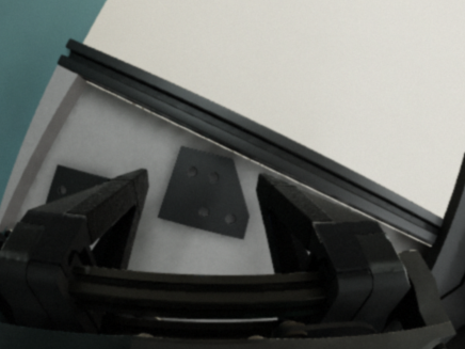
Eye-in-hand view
| the bracket plate seen at [217, 202] grip opening (centimetres) | 5 |
| the bracket plate seen at [217, 202] z-depth (centimetres) | 19 |
